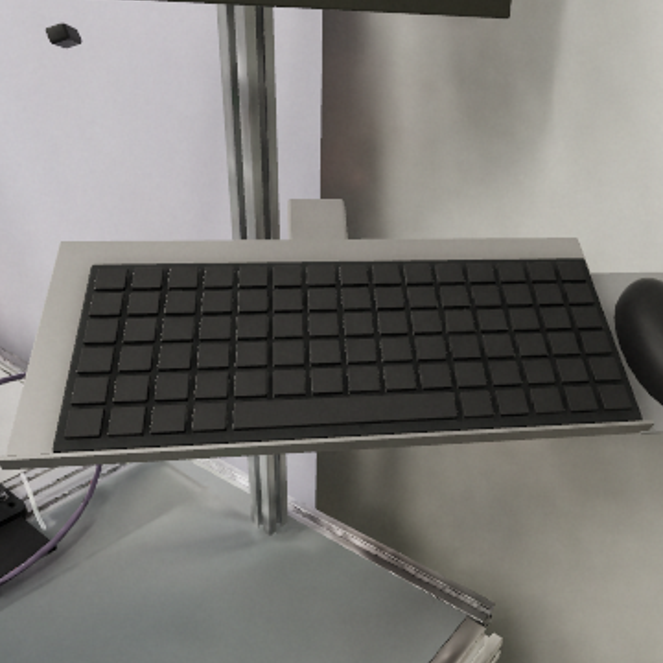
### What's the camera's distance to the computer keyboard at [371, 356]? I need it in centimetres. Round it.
I'd estimate 41 cm.

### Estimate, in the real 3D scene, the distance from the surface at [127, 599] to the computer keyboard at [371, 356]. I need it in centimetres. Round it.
I get 41 cm.

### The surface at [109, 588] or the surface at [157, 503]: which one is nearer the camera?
The surface at [109, 588] is closer to the camera.

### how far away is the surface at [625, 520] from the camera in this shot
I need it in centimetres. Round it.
About 61 cm.

